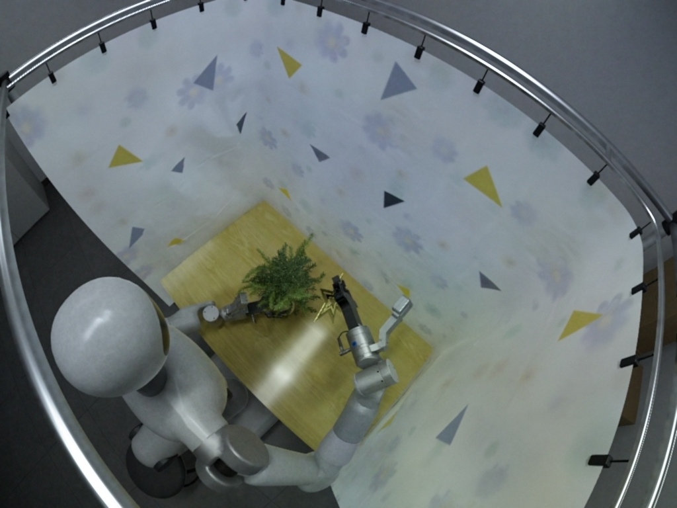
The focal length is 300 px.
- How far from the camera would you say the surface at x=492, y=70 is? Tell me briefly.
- 37.3 cm.
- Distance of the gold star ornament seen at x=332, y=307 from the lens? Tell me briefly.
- I'd say 76.3 cm.
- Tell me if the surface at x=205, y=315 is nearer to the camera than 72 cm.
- no
